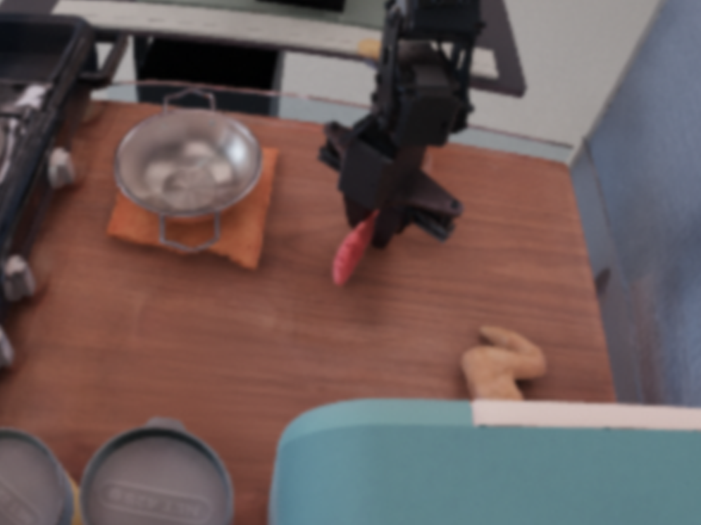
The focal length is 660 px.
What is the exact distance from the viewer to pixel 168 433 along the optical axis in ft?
0.889

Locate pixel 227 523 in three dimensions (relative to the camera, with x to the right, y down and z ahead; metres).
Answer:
(-0.050, 0.105, 0.249)

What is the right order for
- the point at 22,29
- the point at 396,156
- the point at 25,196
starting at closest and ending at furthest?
the point at 396,156, the point at 25,196, the point at 22,29

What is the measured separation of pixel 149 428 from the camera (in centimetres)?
26.7

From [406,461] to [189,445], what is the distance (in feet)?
0.370

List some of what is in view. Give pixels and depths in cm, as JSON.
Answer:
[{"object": "chicken wing", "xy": [518, 354], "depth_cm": 39.4}, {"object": "silver pan", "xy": [182, 187], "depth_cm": 44.3}, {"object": "tomato sauce can", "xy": [156, 476], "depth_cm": 26.3}]

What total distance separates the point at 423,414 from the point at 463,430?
15 millimetres

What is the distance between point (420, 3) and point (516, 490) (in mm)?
211

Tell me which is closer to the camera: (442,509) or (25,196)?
(442,509)

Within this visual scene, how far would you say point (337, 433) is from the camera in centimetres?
21.0

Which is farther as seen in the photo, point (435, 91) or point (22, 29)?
point (22, 29)

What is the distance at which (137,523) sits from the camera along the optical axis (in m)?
0.249

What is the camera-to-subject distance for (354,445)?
20.7cm

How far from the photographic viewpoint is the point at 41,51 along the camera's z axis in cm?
49.5

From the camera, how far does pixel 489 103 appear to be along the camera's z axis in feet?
5.459

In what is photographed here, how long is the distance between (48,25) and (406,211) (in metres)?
0.333

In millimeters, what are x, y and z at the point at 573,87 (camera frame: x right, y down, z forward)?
(639, -509, 1787)

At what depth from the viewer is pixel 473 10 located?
29.5 centimetres
